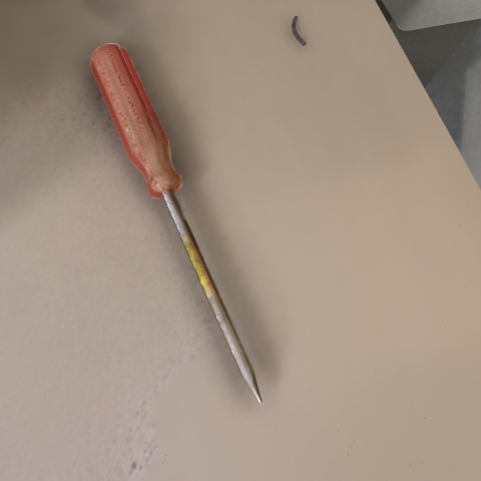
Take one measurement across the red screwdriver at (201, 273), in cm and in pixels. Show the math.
True span ≈ 16.4 cm
Opposite edges: (103, 44), (256, 400)
Apparent span = √((256 - 103)² + (400 - 44)²) = 387 px
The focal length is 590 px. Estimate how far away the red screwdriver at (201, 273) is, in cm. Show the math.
Distance from the camera = focal length × true span / apparent span = 590 × 16.4 / 387 = 25.0 cm
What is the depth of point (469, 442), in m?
0.229
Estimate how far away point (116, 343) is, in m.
0.224
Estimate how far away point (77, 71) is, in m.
0.276
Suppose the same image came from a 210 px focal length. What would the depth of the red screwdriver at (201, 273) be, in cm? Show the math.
Distance from the camera = focal length × true span / apparent span = 210 × 16.4 / 387 = 8.9 cm
